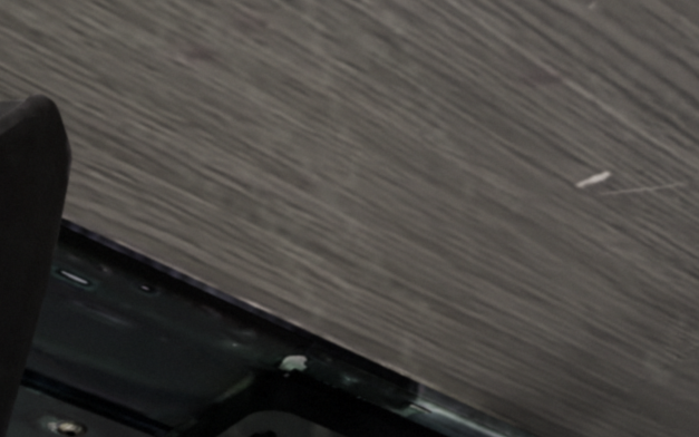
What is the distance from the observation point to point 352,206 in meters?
0.318

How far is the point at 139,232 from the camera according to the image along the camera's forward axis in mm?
332

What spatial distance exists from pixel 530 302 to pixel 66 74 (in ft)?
0.432

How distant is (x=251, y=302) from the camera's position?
13.91 inches

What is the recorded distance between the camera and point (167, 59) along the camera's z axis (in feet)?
0.928

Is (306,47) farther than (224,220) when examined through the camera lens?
No

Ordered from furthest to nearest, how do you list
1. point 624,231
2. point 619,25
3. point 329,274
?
point 329,274 > point 624,231 > point 619,25

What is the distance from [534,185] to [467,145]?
21 millimetres

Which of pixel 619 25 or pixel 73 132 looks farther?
pixel 73 132

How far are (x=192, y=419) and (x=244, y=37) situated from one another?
0.525ft

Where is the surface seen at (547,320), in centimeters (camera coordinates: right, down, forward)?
(5.2, 2.7, 35.2)

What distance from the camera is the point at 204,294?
0.350m

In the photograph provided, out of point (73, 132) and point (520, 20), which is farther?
point (73, 132)

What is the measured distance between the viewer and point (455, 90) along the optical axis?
0.285 m

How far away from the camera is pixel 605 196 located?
0.309 m

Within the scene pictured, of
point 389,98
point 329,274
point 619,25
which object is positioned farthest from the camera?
point 329,274

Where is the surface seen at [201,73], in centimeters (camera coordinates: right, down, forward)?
(-3.1, -3.1, 28.5)

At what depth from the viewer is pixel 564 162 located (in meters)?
0.301

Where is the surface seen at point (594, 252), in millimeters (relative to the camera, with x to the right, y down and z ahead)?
(60, 8, 327)

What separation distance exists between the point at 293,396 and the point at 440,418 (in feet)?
0.164

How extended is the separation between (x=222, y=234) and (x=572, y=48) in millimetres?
103

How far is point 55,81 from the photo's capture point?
0.291 meters

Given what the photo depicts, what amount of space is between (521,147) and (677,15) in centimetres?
5.0
